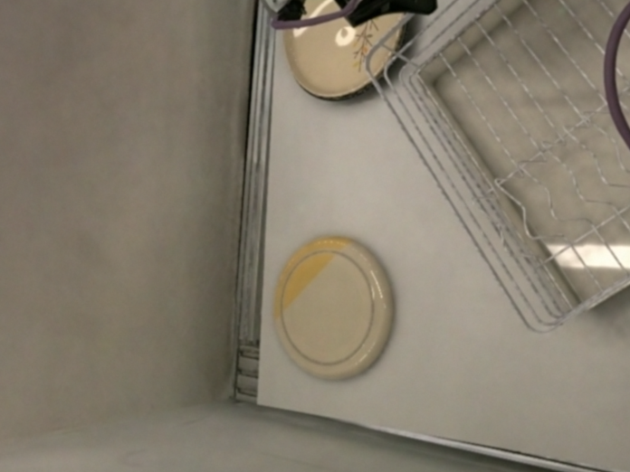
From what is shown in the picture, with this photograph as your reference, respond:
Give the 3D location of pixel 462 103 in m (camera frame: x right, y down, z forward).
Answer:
(0.197, -0.178, 0.928)

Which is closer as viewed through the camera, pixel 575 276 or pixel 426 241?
pixel 575 276

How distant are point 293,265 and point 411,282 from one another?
0.197 m

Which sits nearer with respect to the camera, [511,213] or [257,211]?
[511,213]

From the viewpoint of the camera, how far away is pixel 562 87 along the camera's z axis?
85.2 cm

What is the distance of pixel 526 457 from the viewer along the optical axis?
870mm

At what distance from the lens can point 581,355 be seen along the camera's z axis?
0.829 m

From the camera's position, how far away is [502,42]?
2.955 ft

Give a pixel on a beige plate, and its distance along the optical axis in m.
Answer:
(351, 314), 1.001 m

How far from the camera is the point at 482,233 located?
0.793 meters

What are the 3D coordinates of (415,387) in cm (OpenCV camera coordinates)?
(13.7, 20.7, 95.5)

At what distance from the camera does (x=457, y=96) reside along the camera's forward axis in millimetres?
933

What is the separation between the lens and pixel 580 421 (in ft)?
2.703

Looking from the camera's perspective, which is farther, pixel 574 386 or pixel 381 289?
pixel 381 289

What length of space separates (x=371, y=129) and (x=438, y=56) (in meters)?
0.161

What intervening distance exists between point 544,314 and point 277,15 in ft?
1.587

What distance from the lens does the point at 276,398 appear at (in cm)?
109.6

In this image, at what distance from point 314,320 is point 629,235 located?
455mm
